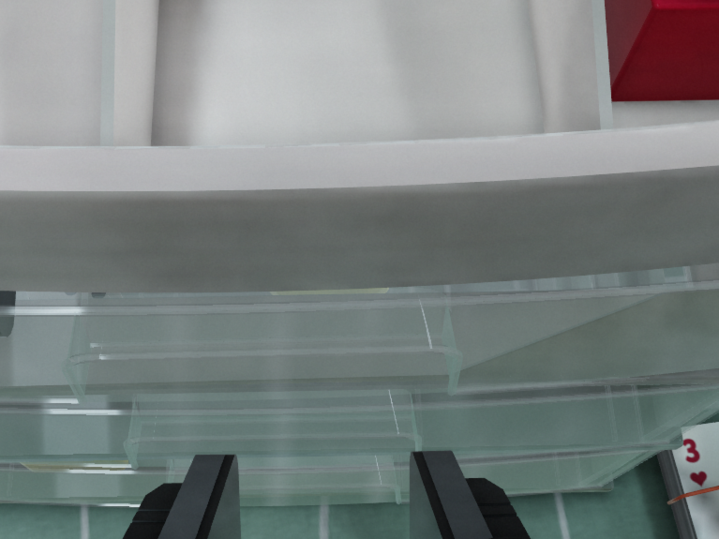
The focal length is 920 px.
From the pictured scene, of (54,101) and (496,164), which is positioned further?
(54,101)

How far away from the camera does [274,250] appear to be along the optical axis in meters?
0.117

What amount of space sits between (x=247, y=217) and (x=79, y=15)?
5.4 cm

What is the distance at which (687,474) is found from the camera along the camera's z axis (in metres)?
0.289

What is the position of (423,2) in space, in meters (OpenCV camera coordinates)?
(0.010, -0.041, 0.143)

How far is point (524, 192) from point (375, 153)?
0.70 inches

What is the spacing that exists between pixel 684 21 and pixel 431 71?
0.116 feet

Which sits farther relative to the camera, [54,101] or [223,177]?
[54,101]

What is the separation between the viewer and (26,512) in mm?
287

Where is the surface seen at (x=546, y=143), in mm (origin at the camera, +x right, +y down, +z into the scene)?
(21, -14, 106)

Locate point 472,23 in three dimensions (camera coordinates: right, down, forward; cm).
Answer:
(1.7, -3.7, 14.2)

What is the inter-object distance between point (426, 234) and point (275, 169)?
0.073 ft

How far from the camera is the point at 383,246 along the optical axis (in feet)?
0.384

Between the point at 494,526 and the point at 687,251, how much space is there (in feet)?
0.155

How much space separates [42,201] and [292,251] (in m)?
0.031

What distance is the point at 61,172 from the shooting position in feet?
0.335

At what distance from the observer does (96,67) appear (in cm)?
13.6

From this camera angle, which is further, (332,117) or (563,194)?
(332,117)

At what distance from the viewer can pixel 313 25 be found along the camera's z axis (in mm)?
140

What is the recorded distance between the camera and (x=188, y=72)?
13.6cm

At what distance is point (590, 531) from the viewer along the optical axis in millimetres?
294
